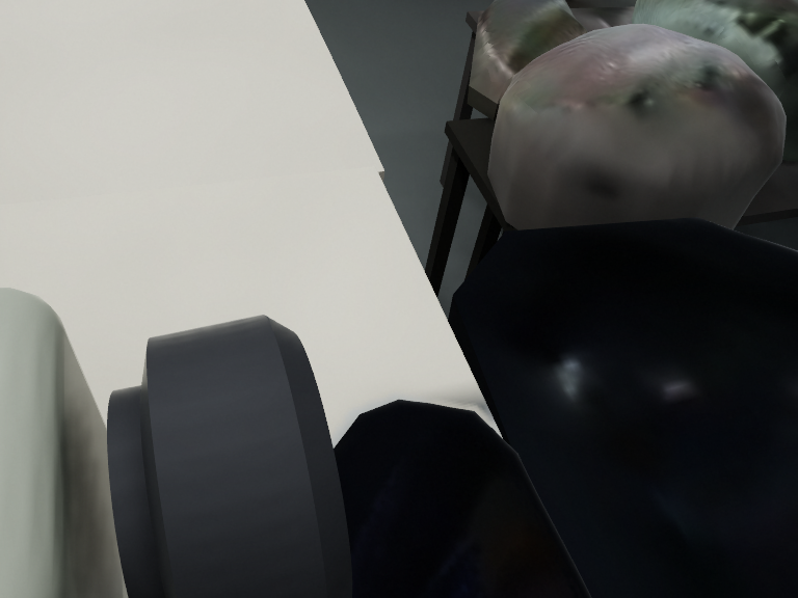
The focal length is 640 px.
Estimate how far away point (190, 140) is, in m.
0.51
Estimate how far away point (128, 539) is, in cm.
11.5
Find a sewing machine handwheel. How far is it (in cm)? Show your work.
Location: (248, 496)
Endpoints: (109, 480), (334, 452)
Span in the image = √((334 − 109)² + (480 − 452)²) = 227 px
Actual span ≈ 4.1 cm
Depth = focal length × actual span / span in the image = 640 × 4.1 / 227 = 11.6 cm
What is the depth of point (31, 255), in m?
0.41
